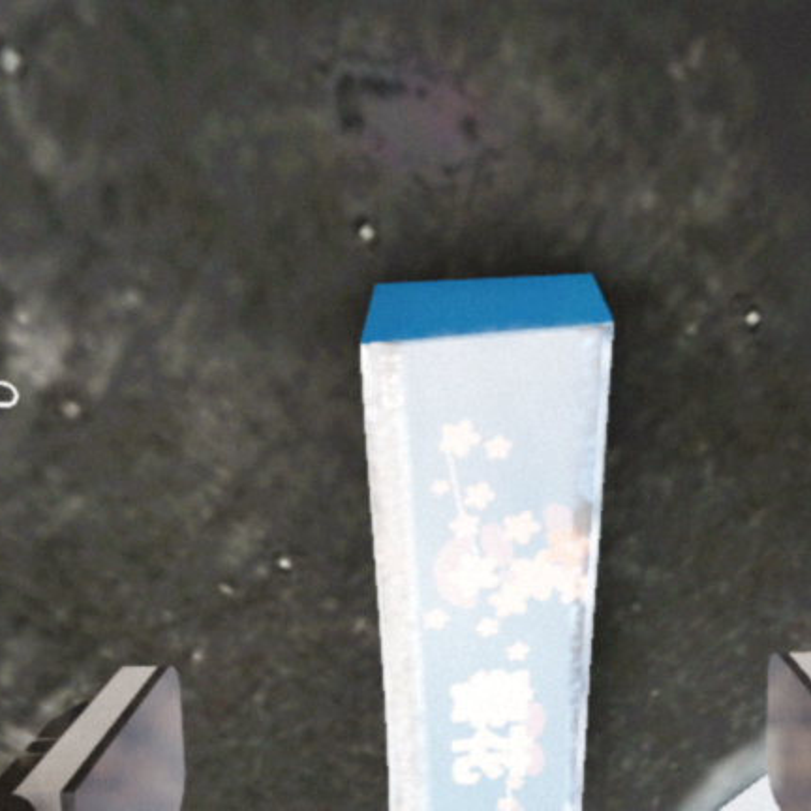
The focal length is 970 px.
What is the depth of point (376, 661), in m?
0.27
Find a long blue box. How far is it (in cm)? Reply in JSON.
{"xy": [483, 528], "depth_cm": 21.1}
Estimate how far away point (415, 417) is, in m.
0.20
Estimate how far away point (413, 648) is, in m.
0.22
